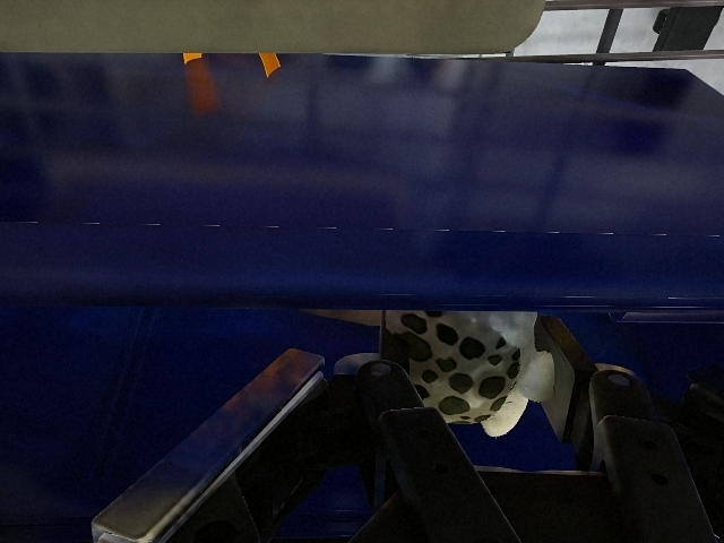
the camera and point (x=28, y=198) less than 6.3 centimeters apart? Return JSON.

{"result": false}

Is point (x=640, y=524) less than 16 centimeters away from where the picture was taken? Return JSON.

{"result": true}

How far off is point (x=298, y=352) from whoever took this picture (cm)? Return JSON.

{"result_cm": 11.9}

point (x=375, y=204) further than 20 centimeters from cam
Return JSON.

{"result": false}

